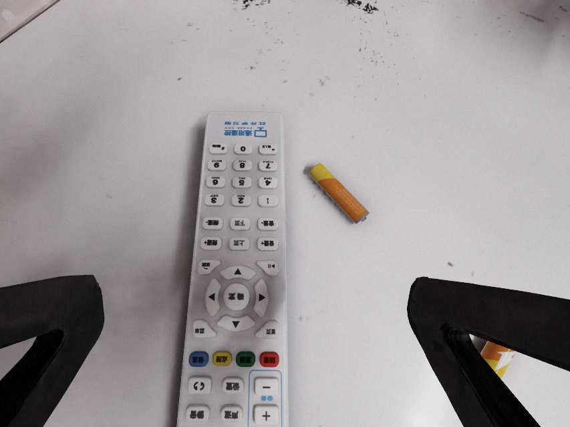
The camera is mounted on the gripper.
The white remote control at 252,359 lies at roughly 110 millimetres from the camera.
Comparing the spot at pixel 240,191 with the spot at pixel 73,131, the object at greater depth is the spot at pixel 73,131.
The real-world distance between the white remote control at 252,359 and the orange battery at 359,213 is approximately 95 millimetres.
